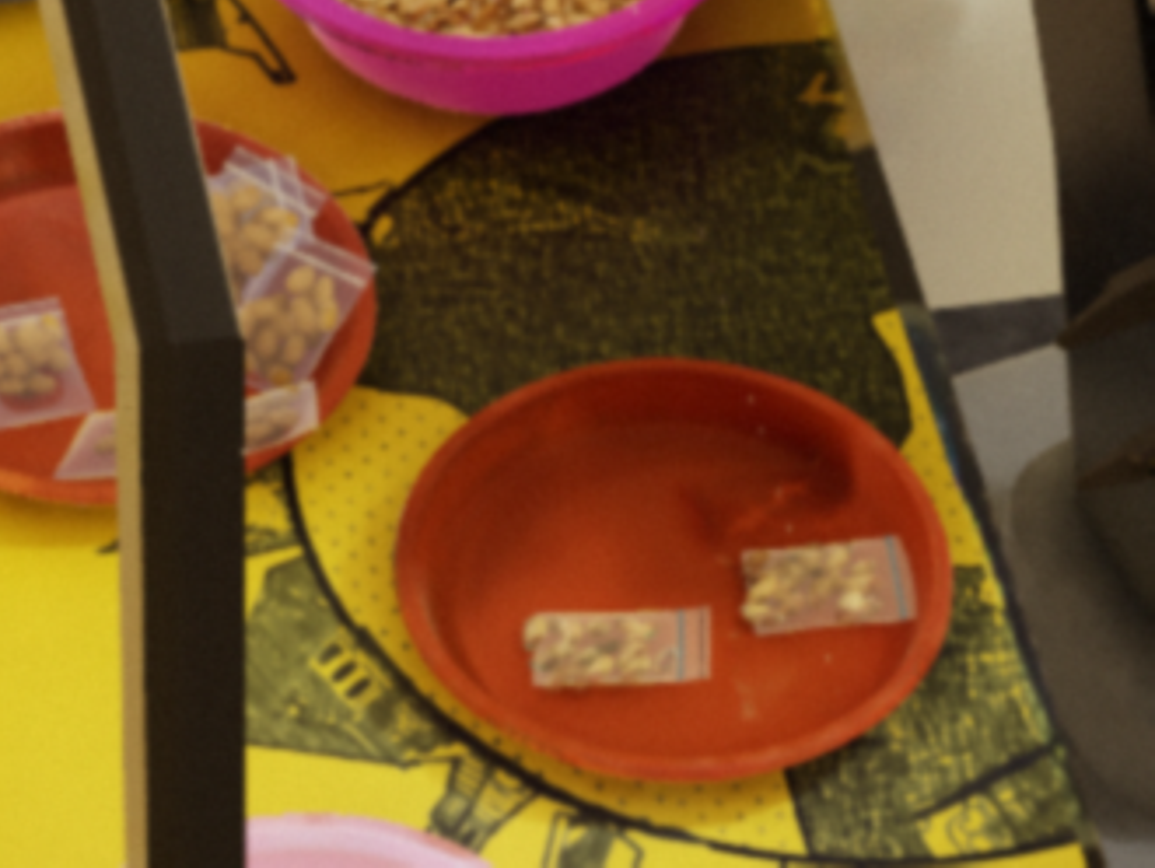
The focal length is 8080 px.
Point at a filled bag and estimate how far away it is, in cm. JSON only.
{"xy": [19, 390], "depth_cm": 370.4}
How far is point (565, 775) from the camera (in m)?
3.551
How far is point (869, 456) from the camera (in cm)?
364.8
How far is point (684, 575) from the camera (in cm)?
363.0
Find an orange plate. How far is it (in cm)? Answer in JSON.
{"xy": [540, 512], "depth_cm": 366.0}
